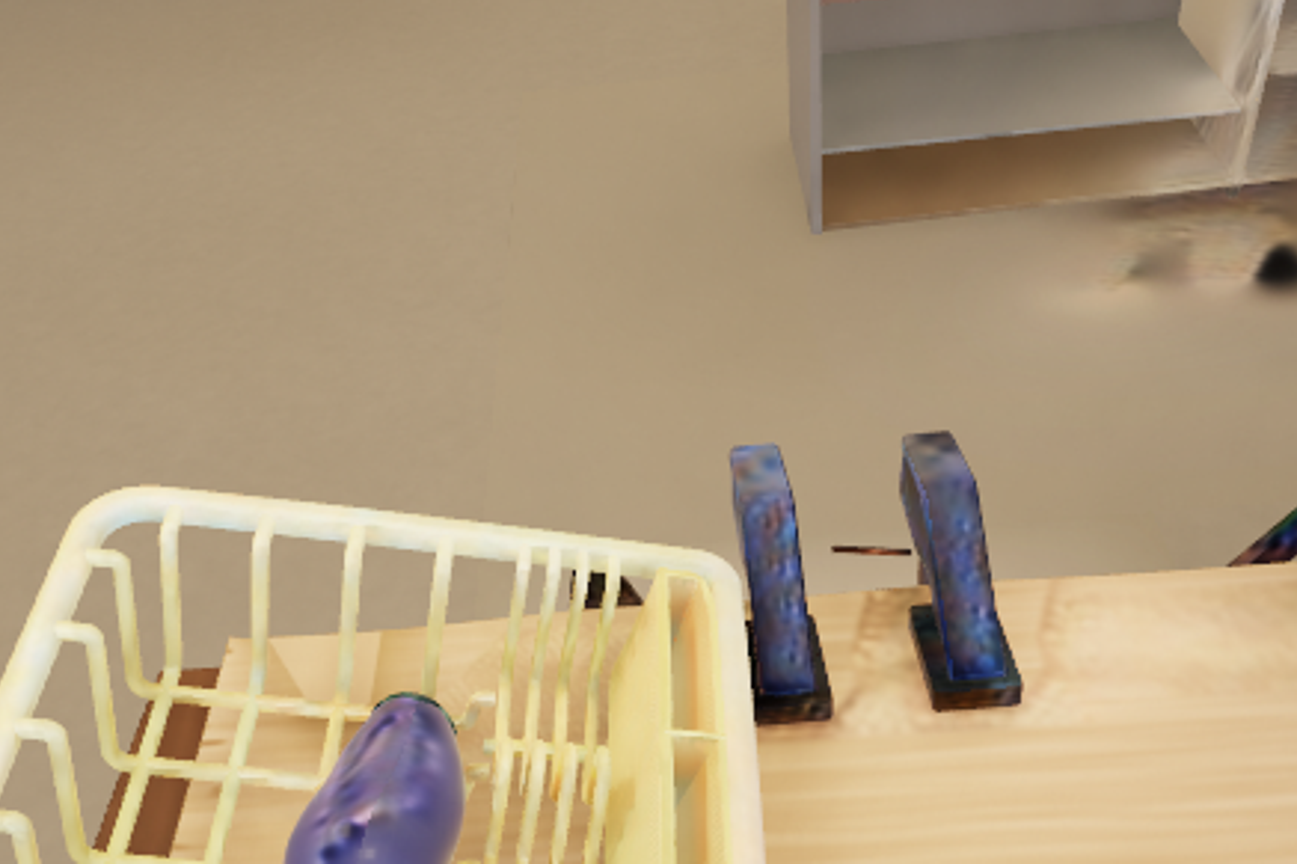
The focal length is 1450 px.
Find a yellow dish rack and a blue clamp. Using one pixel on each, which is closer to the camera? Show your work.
Yellow dish rack: at (687, 815), depth ≈ 36.1 cm
Blue clamp: at (776, 553), depth ≈ 40.6 cm
Comparison: 36.1 < 40.6
Closer: yellow dish rack
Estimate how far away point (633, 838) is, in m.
0.349
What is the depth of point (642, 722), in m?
0.369
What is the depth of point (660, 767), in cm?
34.5
